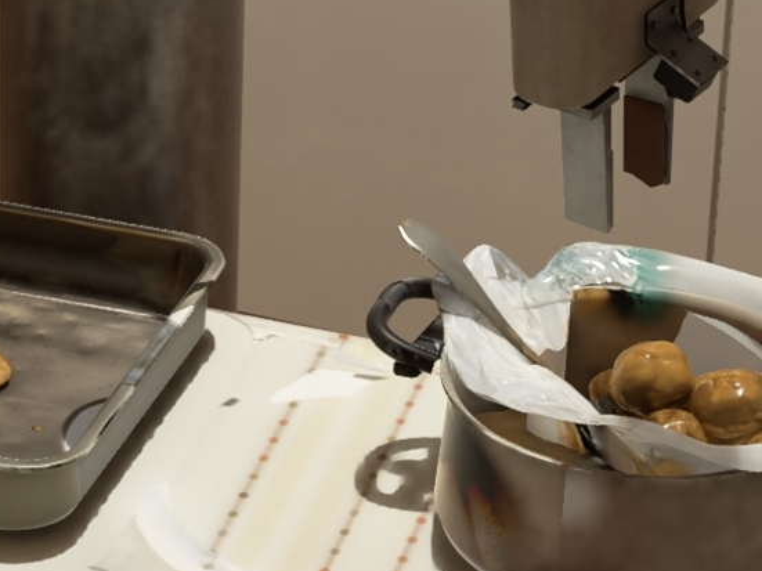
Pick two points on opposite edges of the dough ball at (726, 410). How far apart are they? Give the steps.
Actual size ≈ 3.8 cm
Endpoints: (726, 369), (726, 438)
Size in pixels = 438 − 369 = 69 px
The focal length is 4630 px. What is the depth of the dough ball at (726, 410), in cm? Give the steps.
Distance from the camera = focal length × actual size ÷ size in pixels = 4630 × 3.8 ÷ 69 = 255.0 cm
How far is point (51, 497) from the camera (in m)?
2.501
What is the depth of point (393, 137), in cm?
409.4
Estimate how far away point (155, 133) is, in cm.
289.5
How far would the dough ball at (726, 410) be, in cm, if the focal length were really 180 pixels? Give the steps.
Distance from the camera = focal length × actual size ÷ size in pixels = 180 × 3.8 ÷ 69 = 9.9 cm
